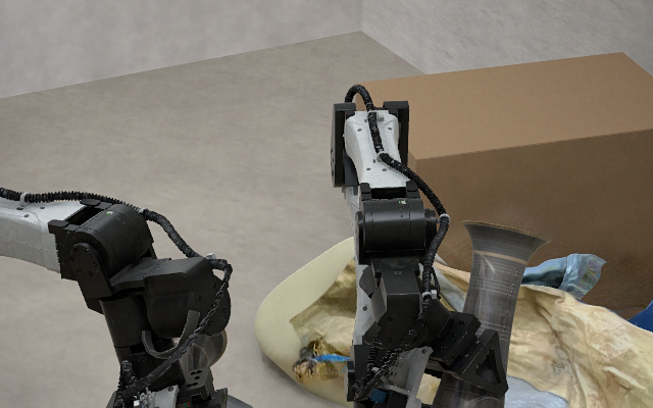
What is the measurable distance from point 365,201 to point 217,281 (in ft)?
0.930

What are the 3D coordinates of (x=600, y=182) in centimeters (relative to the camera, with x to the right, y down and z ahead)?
(41.6, -3.3, 245.6)

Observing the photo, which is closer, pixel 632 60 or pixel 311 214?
pixel 632 60

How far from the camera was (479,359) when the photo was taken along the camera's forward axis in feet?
5.913

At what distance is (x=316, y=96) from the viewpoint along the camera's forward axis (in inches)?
134.00

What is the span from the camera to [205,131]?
127.87 inches

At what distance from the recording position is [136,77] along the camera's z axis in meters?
3.504

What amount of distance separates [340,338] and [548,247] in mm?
382

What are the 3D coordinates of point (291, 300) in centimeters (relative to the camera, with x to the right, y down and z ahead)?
(-5.3, 14.6, 245.1)

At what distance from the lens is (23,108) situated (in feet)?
11.003

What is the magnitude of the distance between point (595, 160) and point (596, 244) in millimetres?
145

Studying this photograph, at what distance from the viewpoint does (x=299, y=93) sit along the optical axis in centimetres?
341.9

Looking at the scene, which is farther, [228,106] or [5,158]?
[228,106]

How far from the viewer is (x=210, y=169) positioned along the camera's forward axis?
308.7cm

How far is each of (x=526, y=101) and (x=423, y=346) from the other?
80.8 cm

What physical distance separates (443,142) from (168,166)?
0.847 m

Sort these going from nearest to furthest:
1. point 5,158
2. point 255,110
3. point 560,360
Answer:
1. point 560,360
2. point 5,158
3. point 255,110

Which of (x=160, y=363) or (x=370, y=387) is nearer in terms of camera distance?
(x=160, y=363)

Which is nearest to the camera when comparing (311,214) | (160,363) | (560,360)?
(160,363)

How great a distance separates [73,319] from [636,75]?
3.243ft

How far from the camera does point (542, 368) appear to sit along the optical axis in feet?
7.430

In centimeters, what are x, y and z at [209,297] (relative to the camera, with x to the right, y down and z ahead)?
(-11.0, 8.8, 152.5)

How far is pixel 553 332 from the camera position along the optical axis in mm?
2262
